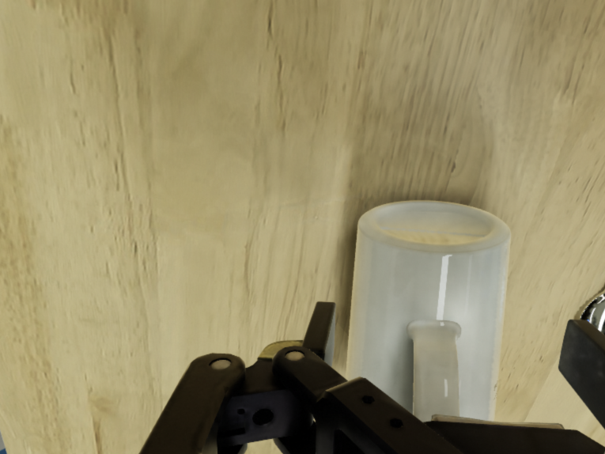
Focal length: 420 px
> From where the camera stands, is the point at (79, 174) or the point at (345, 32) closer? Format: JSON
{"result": "point at (345, 32)"}
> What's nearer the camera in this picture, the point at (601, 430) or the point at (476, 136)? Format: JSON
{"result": "point at (476, 136)"}
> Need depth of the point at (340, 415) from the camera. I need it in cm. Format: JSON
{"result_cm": 8.4}
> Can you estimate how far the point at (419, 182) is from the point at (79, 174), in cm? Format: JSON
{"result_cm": 18.0}
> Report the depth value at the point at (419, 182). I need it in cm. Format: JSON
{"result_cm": 21.3}
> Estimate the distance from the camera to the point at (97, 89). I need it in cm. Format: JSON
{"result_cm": 21.9}
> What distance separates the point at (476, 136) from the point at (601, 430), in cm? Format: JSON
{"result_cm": 23.8}
